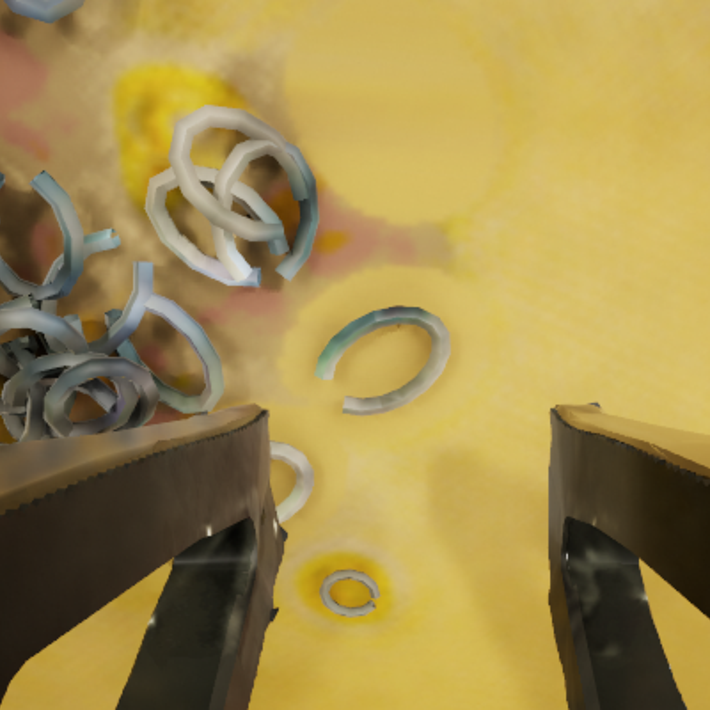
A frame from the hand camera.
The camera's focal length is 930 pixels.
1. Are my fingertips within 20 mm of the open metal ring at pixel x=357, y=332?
No.
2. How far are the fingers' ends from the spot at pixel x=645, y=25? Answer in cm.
I'd put it at 6.1 cm.
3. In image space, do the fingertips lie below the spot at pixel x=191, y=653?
No.
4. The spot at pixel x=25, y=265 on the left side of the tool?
Yes.
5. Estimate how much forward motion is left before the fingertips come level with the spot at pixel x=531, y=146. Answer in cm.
Estimated 3.4 cm.
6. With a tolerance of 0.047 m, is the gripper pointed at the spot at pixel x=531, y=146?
Yes.
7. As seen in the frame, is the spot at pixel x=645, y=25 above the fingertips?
Yes.
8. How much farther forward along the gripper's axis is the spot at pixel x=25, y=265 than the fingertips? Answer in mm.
That'd be 33 mm.
